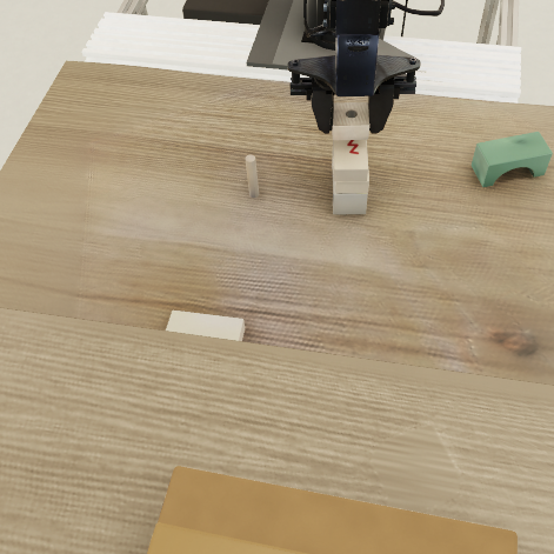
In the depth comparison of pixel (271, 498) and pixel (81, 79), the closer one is pixel (271, 498).
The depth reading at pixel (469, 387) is 0.39 metres.
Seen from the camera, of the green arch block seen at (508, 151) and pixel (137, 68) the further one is pixel (137, 68).
